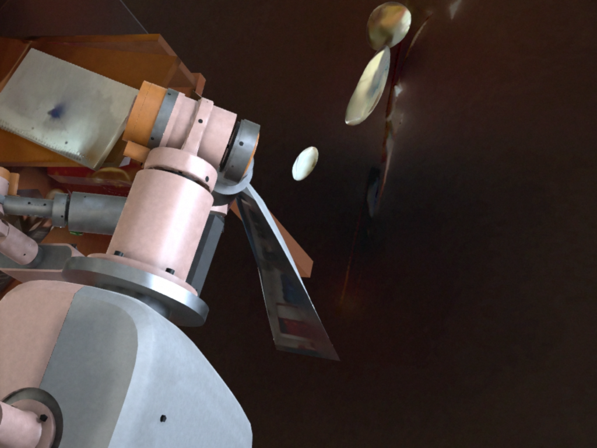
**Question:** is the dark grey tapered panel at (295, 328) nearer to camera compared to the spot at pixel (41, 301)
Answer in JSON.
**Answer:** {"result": false}

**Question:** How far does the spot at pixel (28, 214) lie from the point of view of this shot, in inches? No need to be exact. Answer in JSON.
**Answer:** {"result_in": 60}

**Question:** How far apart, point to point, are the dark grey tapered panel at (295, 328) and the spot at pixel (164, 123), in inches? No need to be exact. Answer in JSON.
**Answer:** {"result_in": 38}

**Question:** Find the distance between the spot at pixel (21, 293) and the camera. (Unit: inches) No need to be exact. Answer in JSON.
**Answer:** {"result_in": 41}

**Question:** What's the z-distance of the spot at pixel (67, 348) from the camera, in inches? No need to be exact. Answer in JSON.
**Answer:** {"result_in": 39}

